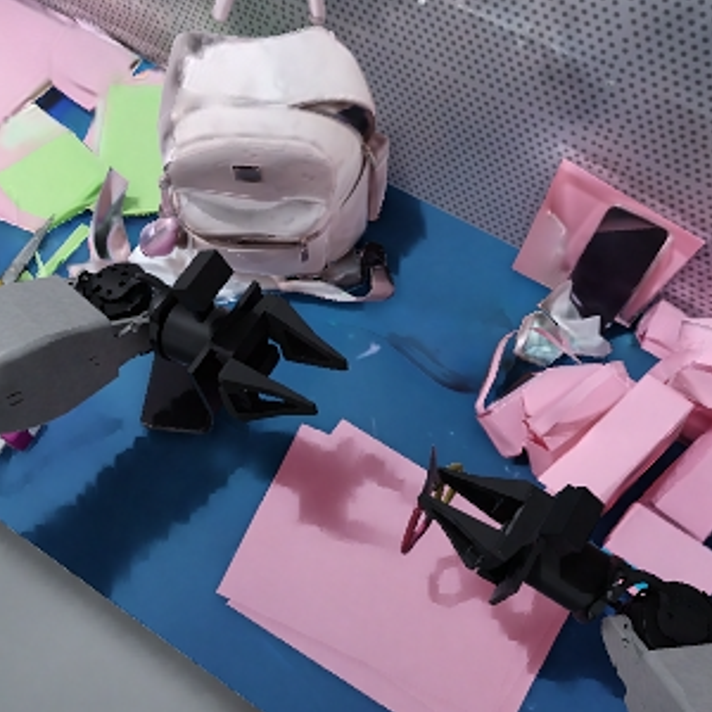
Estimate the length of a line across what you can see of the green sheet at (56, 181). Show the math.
Real size ~ 12.2 cm
Opposite edges: (16, 206), (98, 156)
Size in pixels = sqrt((98 - 16)**2 + (206 - 156)**2) = 96 px
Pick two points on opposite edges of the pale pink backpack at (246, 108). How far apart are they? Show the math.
Real size ~ 22.4 cm
Opposite edges: (161, 96), (374, 127)
Size in pixels = sqrt((374 - 161)**2 + (127 - 96)**2) = 215 px
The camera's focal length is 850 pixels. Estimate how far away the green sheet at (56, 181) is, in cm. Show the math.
Depth = focal length * real size / size in pixels = 850 * 12.2 / 96 = 108.0 cm
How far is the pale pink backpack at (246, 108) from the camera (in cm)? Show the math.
Depth = focal length * real size / size in pixels = 850 * 22.4 / 215 = 88.6 cm
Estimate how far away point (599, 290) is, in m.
0.945
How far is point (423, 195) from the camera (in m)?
1.056
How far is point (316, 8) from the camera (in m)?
0.822
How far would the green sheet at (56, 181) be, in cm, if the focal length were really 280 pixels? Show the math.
Depth = focal length * real size / size in pixels = 280 * 12.2 / 96 = 35.6 cm
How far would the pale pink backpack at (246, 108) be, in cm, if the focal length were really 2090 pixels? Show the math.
Depth = focal length * real size / size in pixels = 2090 * 22.4 / 215 = 217.7 cm
